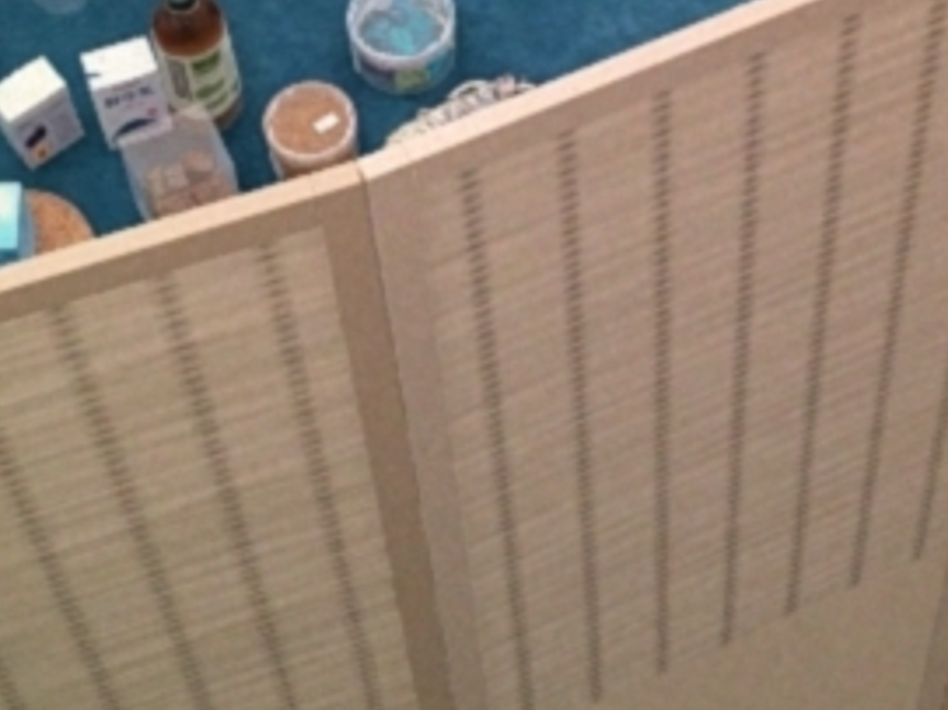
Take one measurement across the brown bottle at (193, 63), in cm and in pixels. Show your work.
Actual size ~ 6.8 cm
Edge pixels: (161, 72), (234, 54)
Size in pixels = sqrt((234 - 161)**2 + (72 - 54)**2) = 75 px
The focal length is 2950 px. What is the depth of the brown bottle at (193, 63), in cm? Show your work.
Distance from the camera = focal length * actual size / size in pixels = 2950 * 6.8 / 75 = 267.5 cm
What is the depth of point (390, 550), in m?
2.01
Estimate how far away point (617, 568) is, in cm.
222.8
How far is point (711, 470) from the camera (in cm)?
215.9
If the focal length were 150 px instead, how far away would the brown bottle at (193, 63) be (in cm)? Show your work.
Distance from the camera = focal length * actual size / size in pixels = 150 * 6.8 / 75 = 13.6 cm
